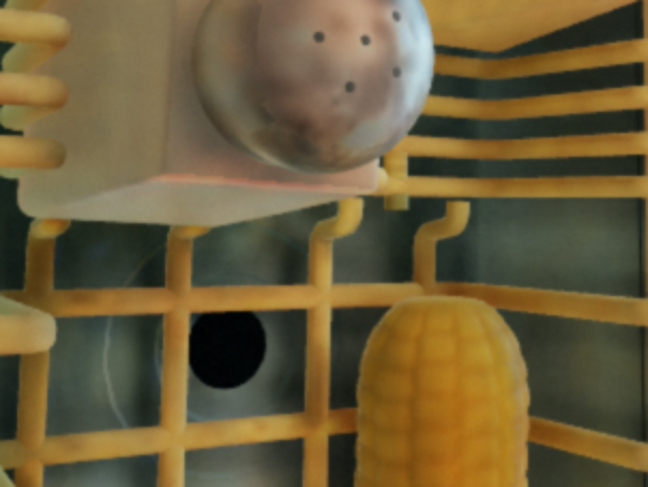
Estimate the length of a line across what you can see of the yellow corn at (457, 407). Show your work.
True size ≈ 3.1 cm
Opposite edges: (356, 407), (527, 407)
Size in the image = 527 - 356 = 171 px
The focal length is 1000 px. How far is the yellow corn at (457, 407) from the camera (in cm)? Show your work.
Depth = focal length · true size / size in the image = 1000 · 3.1 / 171 = 18.1 cm
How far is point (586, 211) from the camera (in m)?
0.197
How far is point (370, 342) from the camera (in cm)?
18.5
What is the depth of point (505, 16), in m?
0.185
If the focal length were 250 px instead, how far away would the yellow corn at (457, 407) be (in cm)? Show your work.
Depth = focal length · true size / size in the image = 250 · 3.1 / 171 = 4.5 cm
